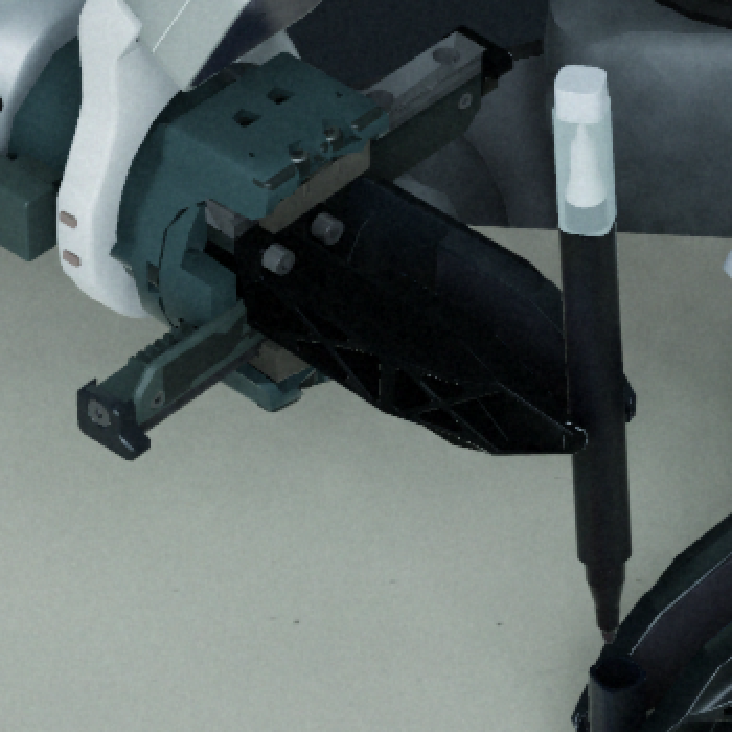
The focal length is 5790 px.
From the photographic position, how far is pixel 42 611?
1265 millimetres

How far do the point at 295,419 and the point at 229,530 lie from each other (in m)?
0.041

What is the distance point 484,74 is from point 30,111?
94 mm

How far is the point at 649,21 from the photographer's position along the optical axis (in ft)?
4.844

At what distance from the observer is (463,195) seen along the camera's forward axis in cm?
151.1

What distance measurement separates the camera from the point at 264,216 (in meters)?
1.155

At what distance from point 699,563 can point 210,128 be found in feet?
0.453

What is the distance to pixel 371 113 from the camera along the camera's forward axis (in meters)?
1.169

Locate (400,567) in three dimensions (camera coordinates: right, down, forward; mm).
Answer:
(8, 44, 1270)

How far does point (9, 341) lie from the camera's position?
4.400ft

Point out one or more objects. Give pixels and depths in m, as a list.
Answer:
- black marker (599, 553): 1.160 m

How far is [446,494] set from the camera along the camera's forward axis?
1289 millimetres

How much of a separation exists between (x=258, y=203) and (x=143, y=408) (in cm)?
4.7

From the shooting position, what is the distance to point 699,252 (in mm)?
1354

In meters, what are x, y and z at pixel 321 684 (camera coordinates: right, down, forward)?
(-0.010, 0.068, 1.240)
